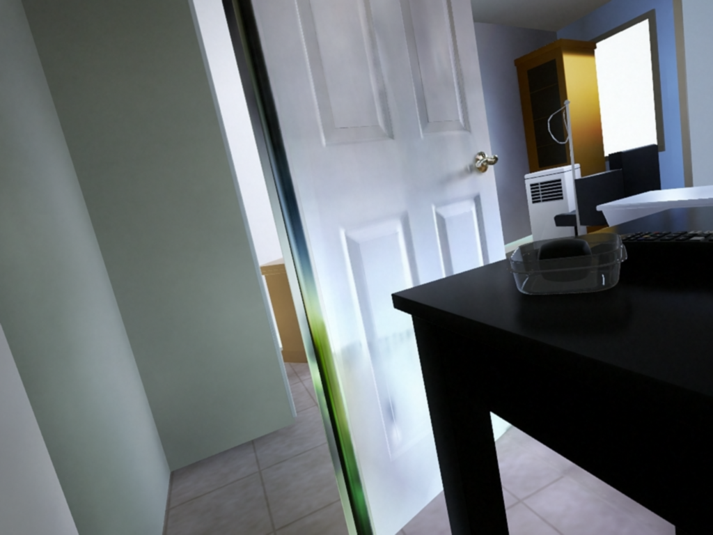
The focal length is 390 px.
<question>Tell me the distance from the camera to the clear plastic container at column 581, row 278.
A) 314 mm
B) 206 mm</question>
<answer>A)</answer>
<question>Tell me the distance from the camera to point column 702, row 453.
A) 190 mm
B) 40 mm
C) 67 mm
D) 113 mm</question>
<answer>A)</answer>
<question>Tell me the distance from the camera to point column 287, row 421.
A) 1686 mm
B) 2518 mm
C) 3760 mm</question>
<answer>A)</answer>
